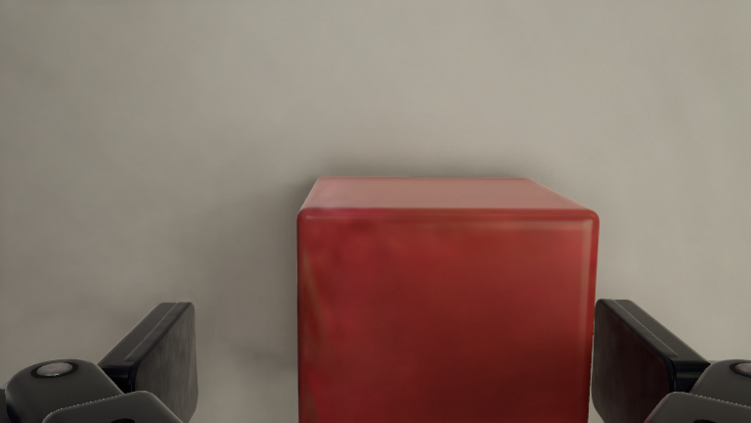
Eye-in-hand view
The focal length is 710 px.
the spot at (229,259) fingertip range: 44 millimeters
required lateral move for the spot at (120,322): Left
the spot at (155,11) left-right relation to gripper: Left
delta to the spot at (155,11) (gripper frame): Left 52 millimeters, up 68 millimeters, forward 18 millimeters
